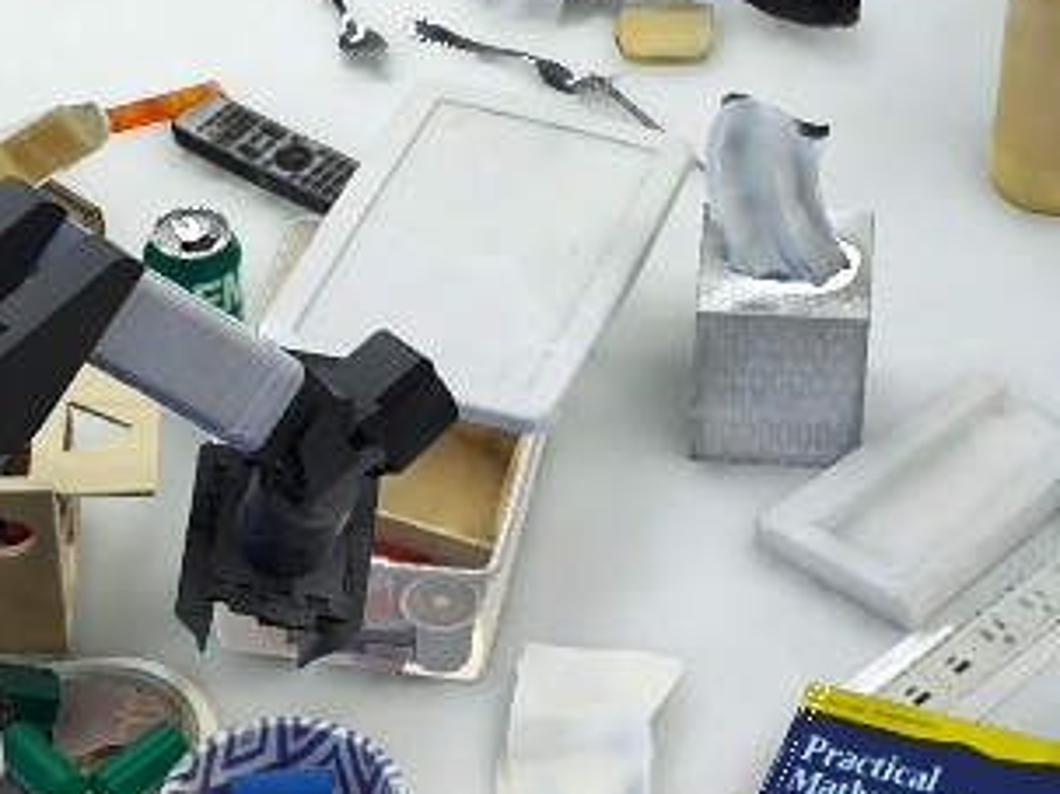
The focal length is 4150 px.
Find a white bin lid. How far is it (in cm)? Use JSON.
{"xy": [474, 173], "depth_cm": 277.6}
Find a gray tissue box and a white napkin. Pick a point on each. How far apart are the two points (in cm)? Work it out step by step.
Gray tissue box: pixel (750, 355), depth: about 265.7 cm
White napkin: pixel (554, 771), depth: about 250.9 cm
Difference in the image plane: about 29.2 cm
Depth difference = 265.7 - 250.9 = 14.8 cm
Distance = sqrt(difference in the image plane^2 + depth difference^2) = sqrt(29.2^2 + 14.8^2) = 32.7 cm
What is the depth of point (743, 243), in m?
2.657
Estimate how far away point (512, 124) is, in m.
2.820
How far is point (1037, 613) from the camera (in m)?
2.601
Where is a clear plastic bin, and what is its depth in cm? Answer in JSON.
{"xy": [407, 606], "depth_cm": 253.7}
